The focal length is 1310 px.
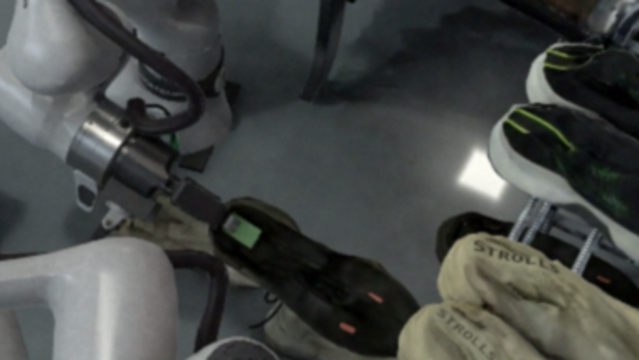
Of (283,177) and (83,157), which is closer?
(83,157)

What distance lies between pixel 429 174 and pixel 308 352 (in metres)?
0.37

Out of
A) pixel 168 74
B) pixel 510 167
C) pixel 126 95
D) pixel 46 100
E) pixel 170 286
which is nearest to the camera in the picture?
pixel 170 286

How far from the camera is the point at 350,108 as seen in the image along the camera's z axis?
1.95 meters

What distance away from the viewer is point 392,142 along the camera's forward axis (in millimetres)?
1920

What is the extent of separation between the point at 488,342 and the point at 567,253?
500 mm

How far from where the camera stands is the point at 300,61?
2002mm

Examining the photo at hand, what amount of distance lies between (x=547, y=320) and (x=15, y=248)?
90.5cm

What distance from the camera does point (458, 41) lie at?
205.1 cm

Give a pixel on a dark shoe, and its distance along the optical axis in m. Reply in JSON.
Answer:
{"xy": [342, 283], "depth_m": 1.474}

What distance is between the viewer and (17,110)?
1.46 metres

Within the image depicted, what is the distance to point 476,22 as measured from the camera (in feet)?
6.82

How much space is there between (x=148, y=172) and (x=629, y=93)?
1.749 feet

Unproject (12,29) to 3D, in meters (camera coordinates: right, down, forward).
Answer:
(-0.317, -0.155, 1.368)

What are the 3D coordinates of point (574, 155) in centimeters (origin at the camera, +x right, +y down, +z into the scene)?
(23.3, -2.2, 119.4)

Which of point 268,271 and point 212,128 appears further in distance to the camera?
point 212,128

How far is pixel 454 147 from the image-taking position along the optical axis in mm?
1922

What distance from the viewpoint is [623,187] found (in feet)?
3.88
